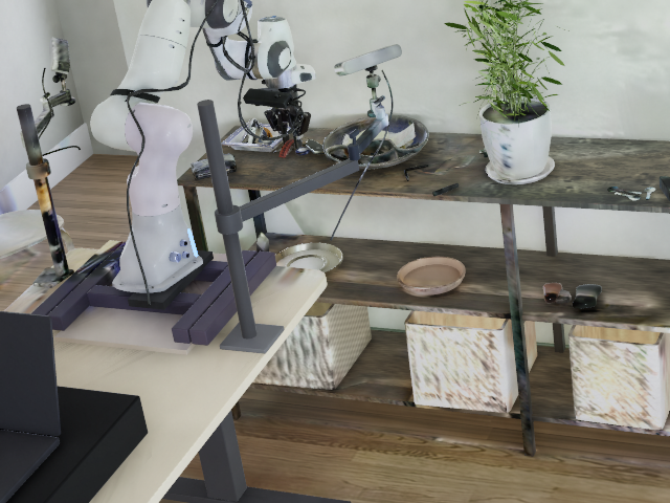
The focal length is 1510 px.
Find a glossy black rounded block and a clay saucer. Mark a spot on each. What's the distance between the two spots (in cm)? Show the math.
Glossy black rounded block: at (586, 297), depth ~ 373.7 cm
Clay saucer: at (428, 276), depth ~ 397.8 cm
Difference across the image ~ 37.9 cm
Depth difference = 397.8 - 373.7 = 24.1 cm
Total distance = sqrt(difference across the image**2 + depth difference**2) = sqrt(37.9**2 + 24.1**2) = 44.9 cm
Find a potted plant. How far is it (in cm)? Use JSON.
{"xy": [525, 129], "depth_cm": 356.1}
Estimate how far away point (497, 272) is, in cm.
395.8
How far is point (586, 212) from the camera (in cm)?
394.3
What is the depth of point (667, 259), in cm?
391.7
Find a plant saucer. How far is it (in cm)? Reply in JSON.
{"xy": [488, 172], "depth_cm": 369.0}
